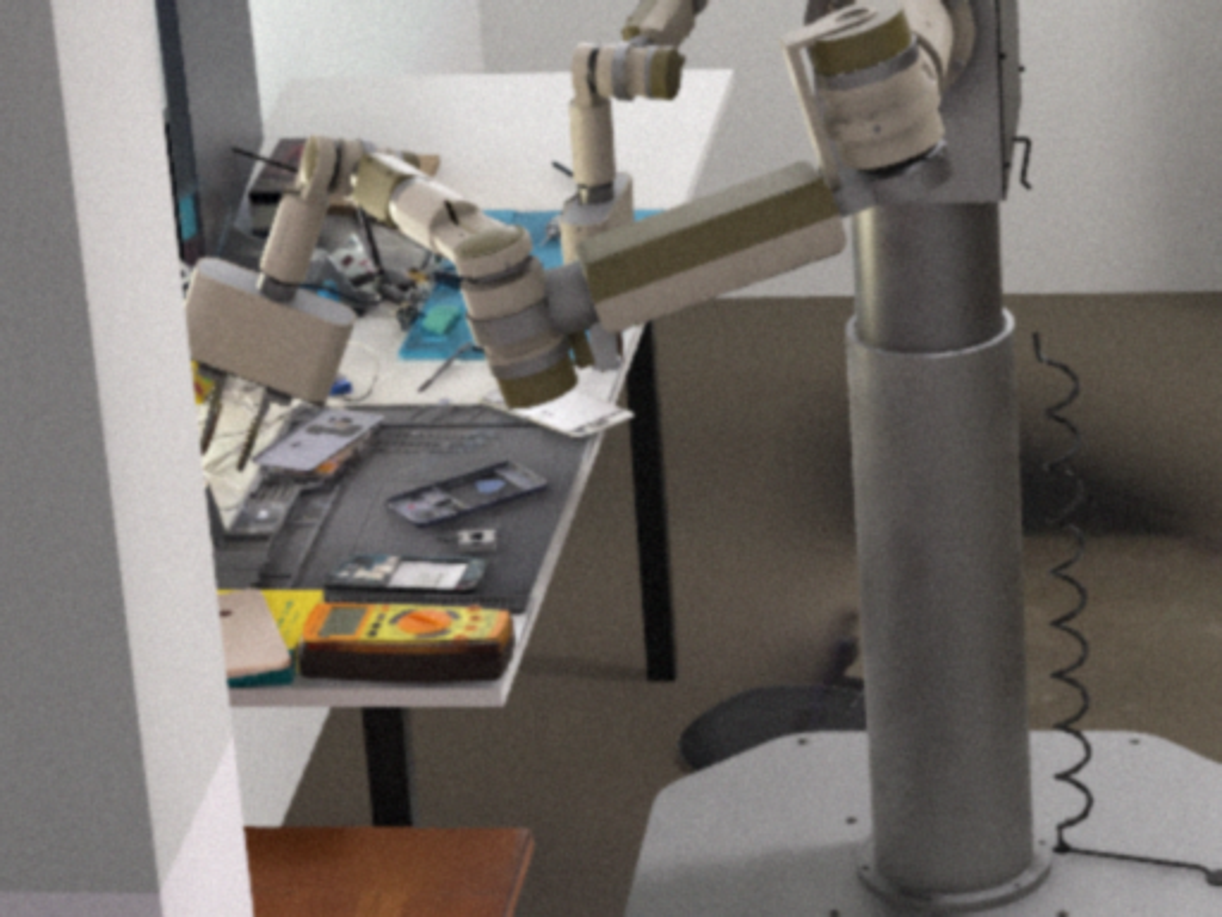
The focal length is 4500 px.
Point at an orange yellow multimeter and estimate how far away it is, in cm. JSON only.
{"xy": [428, 648], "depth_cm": 388.1}
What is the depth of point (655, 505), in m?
5.546
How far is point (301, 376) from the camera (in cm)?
408.3
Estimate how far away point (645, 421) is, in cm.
550.2
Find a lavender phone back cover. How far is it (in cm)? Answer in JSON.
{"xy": [318, 435], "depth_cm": 437.6}
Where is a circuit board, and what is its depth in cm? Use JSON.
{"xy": [435, 569], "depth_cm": 409.7}
